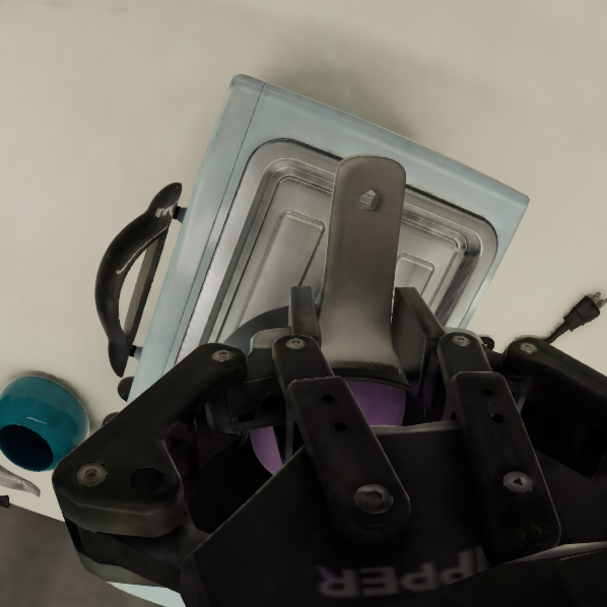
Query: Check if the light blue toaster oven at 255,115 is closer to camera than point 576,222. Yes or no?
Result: yes
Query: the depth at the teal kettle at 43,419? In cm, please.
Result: Maybe 48 centimetres.
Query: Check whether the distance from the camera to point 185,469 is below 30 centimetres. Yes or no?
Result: yes
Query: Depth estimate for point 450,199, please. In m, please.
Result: Approximately 0.26 metres.
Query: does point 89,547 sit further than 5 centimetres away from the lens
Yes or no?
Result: yes
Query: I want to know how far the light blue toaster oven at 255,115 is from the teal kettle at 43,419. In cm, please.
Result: I'd say 42 centimetres.
